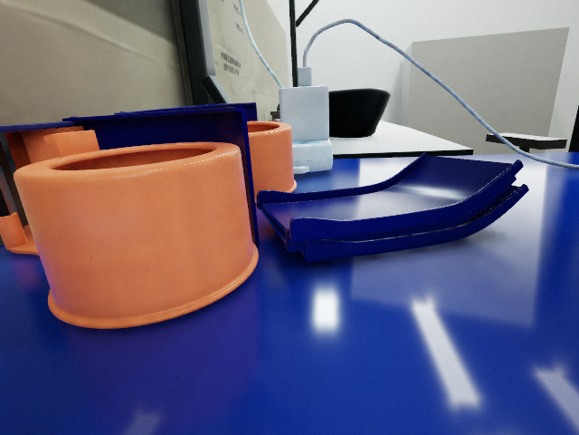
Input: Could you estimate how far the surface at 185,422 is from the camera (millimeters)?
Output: 67 millimetres
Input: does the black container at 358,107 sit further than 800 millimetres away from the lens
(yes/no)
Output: no
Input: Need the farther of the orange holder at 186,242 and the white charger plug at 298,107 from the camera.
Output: the white charger plug
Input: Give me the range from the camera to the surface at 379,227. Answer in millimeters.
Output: 128 millimetres
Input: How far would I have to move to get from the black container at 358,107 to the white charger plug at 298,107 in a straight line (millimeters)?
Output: 396 millimetres
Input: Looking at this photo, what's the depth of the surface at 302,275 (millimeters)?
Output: 124 millimetres
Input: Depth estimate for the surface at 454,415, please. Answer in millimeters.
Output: 66 millimetres
